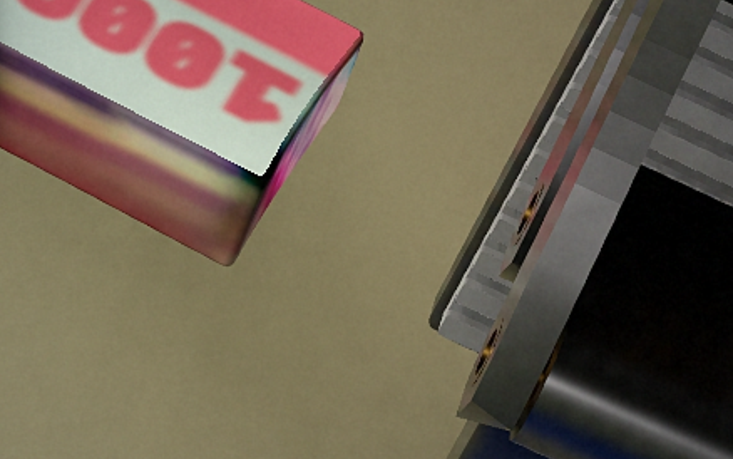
Between the spot at (x=243, y=67) and the spot at (x=44, y=240), which is further from where the shot was taken? Use a full sentence.
Answer:
Out of the spot at (x=44, y=240) and the spot at (x=243, y=67), the one further from the camera is the spot at (x=44, y=240).
In terms of distance from the camera, by what margin does the spot at (x=154, y=19) exceed the spot at (x=539, y=190)? Use a full sentence.
Answer:
Behind the spot at (x=539, y=190), at a greater camera distance, sits the spot at (x=154, y=19), by 13 centimetres.
Can you tell if the spot at (x=489, y=156) is closer to the camera than the spot at (x=491, y=334)?
Answer:
No
Quick one: depth of the spot at (x=74, y=436)? Use a full sentence.
Answer:
The spot at (x=74, y=436) sits 78 centimetres from the camera.
